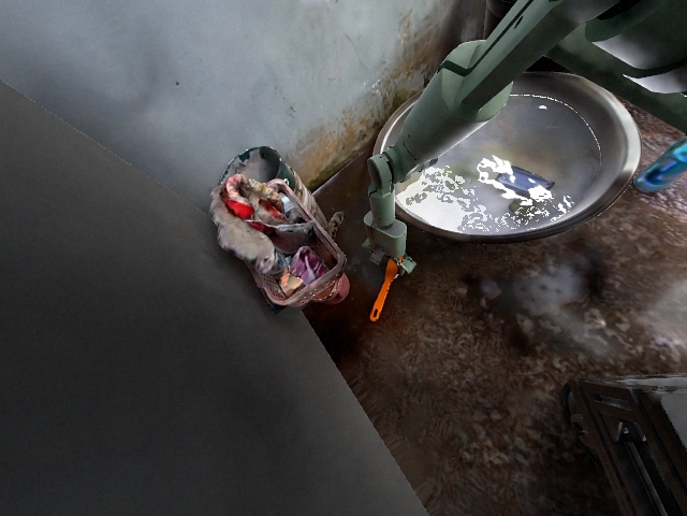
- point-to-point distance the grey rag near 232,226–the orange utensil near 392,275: 0.432 m
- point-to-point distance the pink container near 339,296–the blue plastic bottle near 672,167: 0.791 m
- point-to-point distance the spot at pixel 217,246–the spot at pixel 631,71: 0.466 m
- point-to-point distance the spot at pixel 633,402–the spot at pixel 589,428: 0.107 m
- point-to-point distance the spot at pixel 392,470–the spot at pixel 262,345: 0.289 m
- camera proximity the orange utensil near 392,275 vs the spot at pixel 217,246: the spot at pixel 217,246
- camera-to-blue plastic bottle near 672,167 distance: 0.494 m
